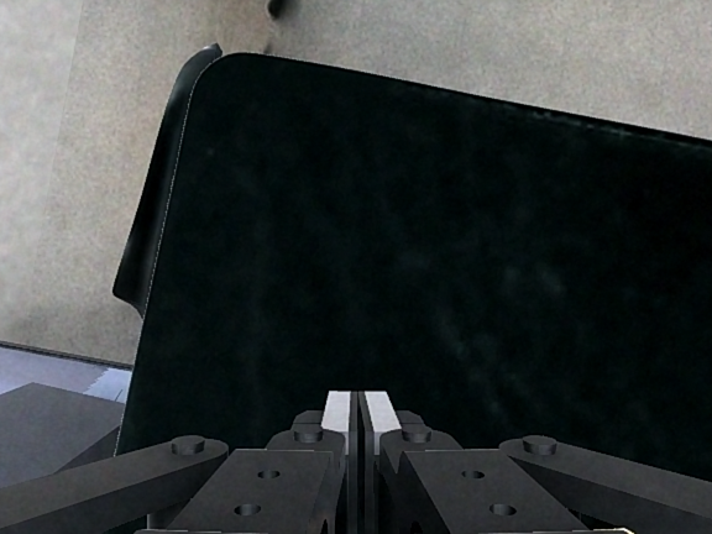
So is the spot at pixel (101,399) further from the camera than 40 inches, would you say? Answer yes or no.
no
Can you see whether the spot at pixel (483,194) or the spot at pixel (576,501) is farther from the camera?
spot at pixel (483,194)
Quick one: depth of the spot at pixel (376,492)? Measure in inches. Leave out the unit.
3.6
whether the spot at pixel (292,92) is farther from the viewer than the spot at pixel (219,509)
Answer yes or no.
yes
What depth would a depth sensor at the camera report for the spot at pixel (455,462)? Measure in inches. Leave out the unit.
2.5
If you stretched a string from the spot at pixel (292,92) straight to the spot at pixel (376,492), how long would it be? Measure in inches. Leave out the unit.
12.0
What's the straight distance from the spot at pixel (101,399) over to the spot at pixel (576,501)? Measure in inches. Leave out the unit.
27.6
